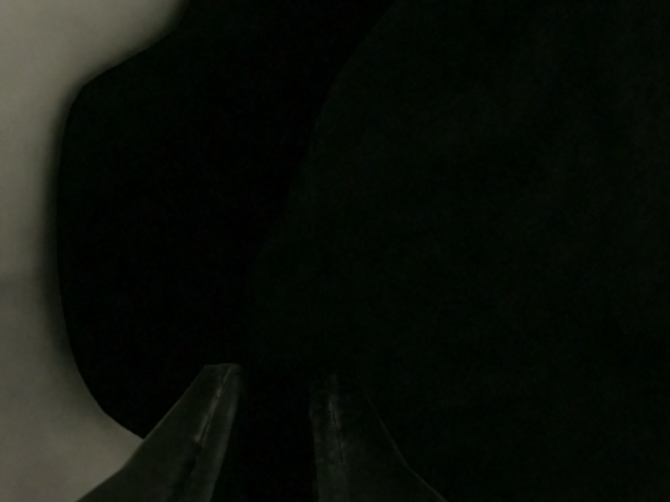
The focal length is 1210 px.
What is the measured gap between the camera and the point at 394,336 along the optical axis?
168 millimetres

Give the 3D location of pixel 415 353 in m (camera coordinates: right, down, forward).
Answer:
(0.011, 0.015, 0.172)

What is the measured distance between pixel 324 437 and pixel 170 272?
0.092 meters

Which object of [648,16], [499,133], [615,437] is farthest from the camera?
[615,437]

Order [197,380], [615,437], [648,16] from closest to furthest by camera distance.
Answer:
[197,380] → [648,16] → [615,437]

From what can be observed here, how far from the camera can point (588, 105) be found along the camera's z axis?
0.208 metres

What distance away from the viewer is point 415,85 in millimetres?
156

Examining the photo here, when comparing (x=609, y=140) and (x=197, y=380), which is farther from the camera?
(x=609, y=140)

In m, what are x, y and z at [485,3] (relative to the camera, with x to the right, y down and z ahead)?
(0.020, -0.033, 0.159)

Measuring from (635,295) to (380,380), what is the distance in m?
0.094

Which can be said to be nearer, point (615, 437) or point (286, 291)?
point (286, 291)

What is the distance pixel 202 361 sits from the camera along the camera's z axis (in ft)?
0.698

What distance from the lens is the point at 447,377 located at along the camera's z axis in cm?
17.9

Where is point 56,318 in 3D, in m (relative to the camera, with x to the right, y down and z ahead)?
(-0.047, 0.011, 0.202)

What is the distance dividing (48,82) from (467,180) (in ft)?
0.224

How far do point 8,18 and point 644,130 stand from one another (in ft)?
0.371

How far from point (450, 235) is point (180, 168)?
0.047m

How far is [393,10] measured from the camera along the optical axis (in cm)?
14.6

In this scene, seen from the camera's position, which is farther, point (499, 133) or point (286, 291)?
point (499, 133)

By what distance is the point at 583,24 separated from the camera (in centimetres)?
19.8

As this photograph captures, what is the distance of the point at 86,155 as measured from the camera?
0.189 metres

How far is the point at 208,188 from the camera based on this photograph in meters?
0.200
